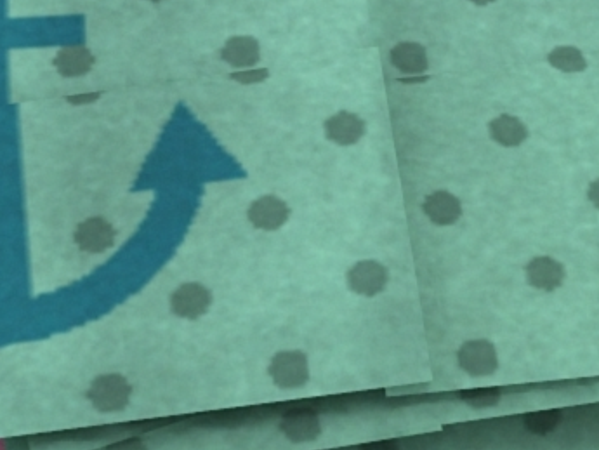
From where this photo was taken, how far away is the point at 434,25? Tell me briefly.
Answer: Its depth is about 56 centimeters.
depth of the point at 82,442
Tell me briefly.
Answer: Its depth is about 51 centimeters.
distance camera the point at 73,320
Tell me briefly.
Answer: The point at 73,320 sits about 52 centimeters away.
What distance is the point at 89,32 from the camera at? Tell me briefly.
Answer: Estimated at 55 centimeters.
